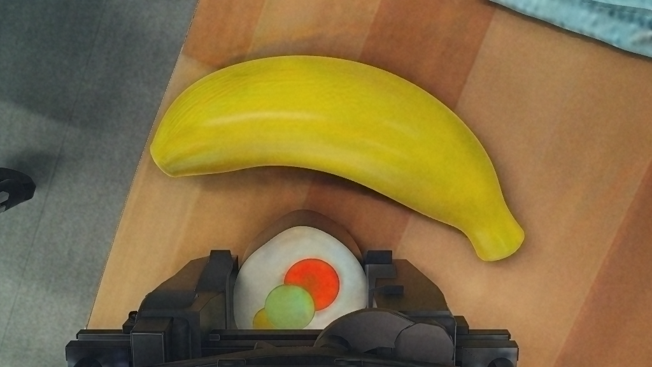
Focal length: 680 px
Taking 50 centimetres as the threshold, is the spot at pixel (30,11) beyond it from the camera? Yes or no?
yes
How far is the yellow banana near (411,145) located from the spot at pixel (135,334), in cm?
7.7
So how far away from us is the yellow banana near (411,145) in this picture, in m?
0.166
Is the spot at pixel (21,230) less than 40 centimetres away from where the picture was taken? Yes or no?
no
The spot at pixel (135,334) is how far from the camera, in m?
0.137
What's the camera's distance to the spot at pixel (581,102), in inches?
7.6
